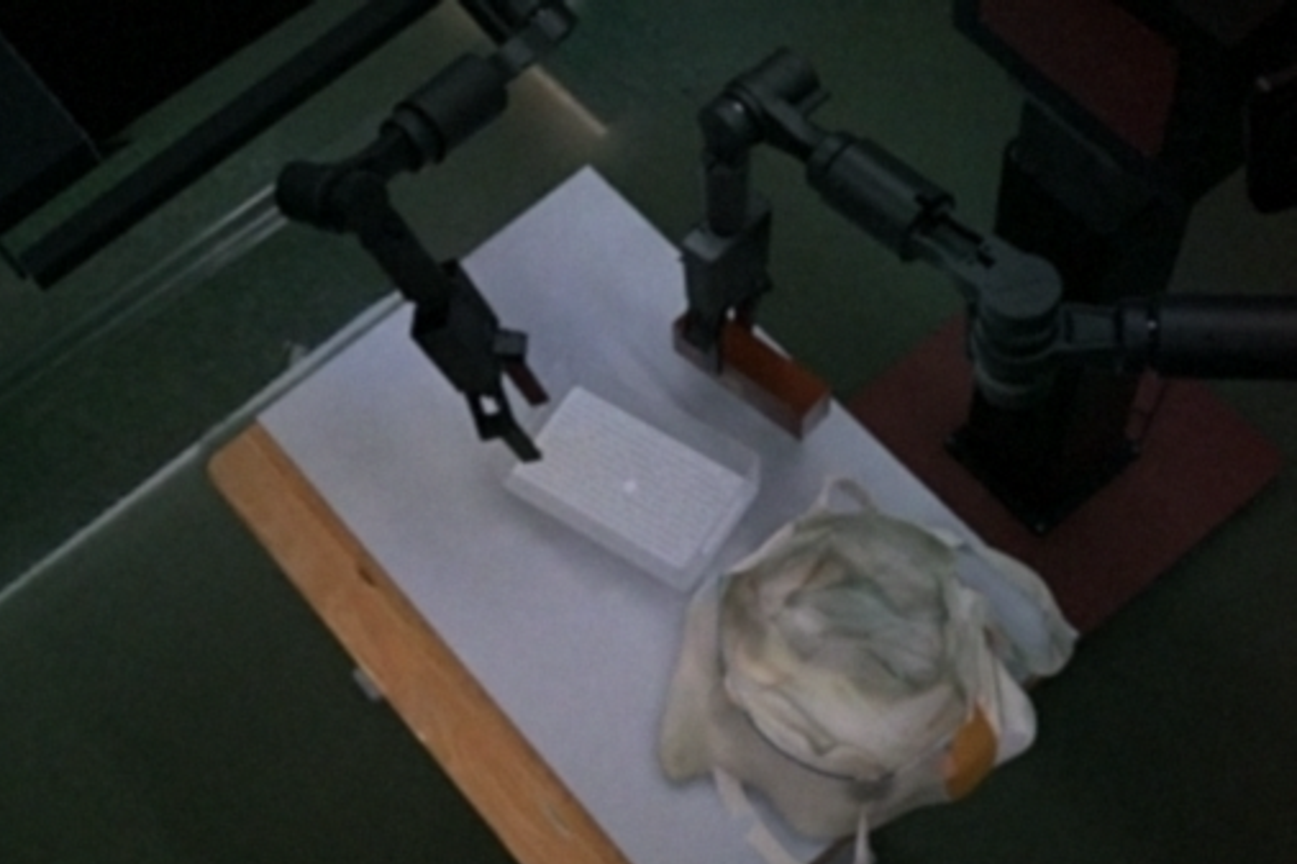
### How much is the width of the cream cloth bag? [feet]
1.3

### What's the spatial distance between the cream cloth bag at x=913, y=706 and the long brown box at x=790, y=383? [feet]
1.2

